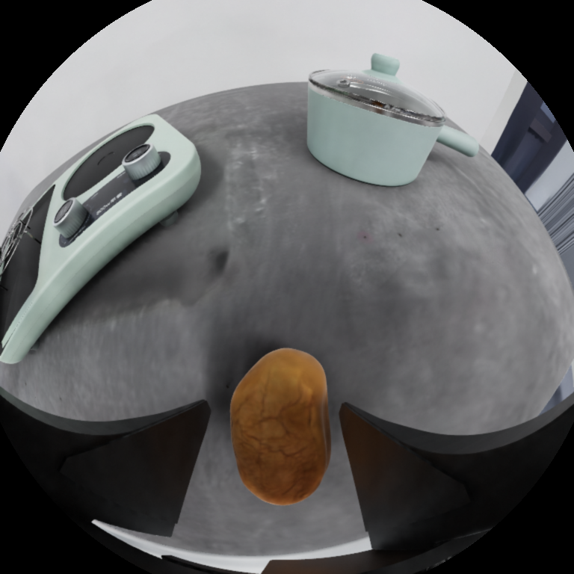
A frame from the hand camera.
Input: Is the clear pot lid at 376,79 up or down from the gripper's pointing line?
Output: Up.
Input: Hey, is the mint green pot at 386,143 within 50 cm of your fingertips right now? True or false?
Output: True.
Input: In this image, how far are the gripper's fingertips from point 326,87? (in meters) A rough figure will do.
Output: 0.25 m.
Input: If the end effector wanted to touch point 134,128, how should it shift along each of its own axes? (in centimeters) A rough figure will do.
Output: Left 22 cm, then up 23 cm, then forward 23 cm.
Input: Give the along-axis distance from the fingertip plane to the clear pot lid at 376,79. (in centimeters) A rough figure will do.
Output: 13 cm.
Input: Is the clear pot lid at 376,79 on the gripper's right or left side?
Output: Right.
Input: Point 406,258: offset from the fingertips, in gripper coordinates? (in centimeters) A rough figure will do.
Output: Right 11 cm, then up 5 cm, then forward 10 cm.
